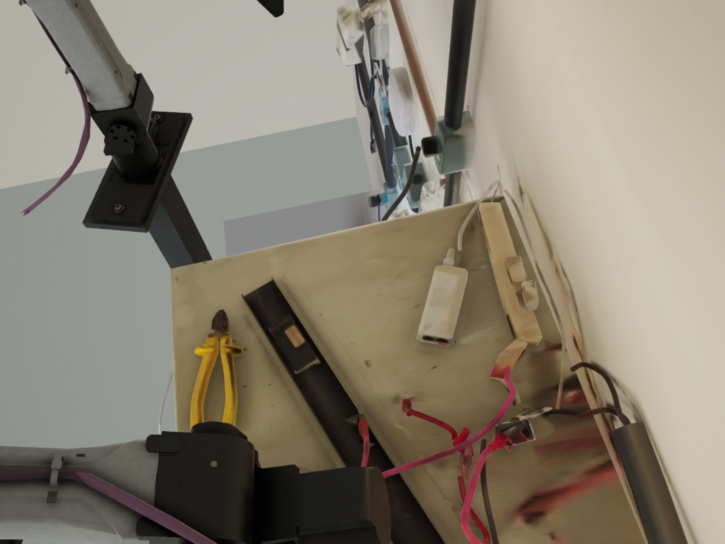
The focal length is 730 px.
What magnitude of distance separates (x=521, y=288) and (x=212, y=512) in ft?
1.73

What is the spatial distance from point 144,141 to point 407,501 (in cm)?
61.4

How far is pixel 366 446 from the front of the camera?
794 mm

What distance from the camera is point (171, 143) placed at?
3.624ft

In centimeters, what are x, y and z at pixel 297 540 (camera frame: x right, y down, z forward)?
(-4.5, 18.7, 50.6)

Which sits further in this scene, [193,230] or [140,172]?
[193,230]

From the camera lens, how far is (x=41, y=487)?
0.43 m

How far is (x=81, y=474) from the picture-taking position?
434 mm

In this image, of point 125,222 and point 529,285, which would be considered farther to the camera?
point 125,222

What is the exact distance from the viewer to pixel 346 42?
6.107 feet

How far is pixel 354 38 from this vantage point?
6.029 feet

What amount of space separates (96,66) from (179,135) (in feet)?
0.76

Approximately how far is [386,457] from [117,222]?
1.707 ft

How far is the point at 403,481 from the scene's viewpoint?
2.625 feet

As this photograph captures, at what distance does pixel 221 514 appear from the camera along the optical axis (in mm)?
451

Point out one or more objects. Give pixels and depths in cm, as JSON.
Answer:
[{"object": "long black channel", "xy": [342, 419], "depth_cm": 85.0}, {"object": "dark network connector", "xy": [524, 429], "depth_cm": 76.2}, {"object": "black rectangular block", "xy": [287, 333], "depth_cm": 91.5}, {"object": "red cable", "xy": [459, 445], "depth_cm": 76.9}, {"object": "yellow handled cutting pliers", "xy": [201, 382], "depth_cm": 87.8}, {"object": "white power adapter", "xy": [435, 324], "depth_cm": 87.0}]

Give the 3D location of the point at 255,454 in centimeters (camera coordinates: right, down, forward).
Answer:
(-7.7, 13.1, 52.5)

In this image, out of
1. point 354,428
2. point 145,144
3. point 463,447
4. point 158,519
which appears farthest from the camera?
point 145,144
